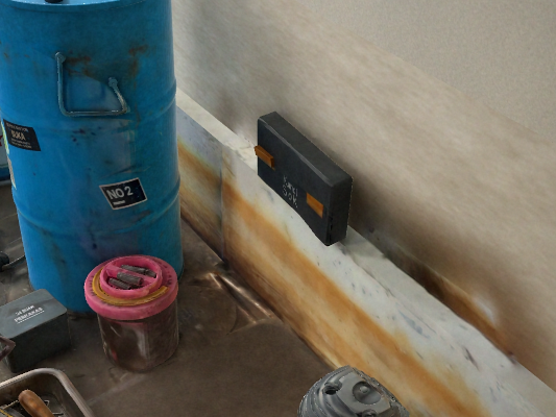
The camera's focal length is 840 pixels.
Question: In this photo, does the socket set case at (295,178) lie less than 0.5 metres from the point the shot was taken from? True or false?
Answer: False.

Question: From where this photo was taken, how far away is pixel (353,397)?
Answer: 1.1 metres.

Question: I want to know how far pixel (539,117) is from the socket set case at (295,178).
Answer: 0.4 metres.

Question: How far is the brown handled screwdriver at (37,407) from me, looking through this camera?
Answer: 1.2 metres.

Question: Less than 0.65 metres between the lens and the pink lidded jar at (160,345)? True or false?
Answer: False.

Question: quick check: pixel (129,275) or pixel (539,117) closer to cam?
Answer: Pixel (539,117).

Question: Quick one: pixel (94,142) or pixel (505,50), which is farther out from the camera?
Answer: Pixel (94,142).

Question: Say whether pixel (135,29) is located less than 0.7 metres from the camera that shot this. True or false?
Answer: False.

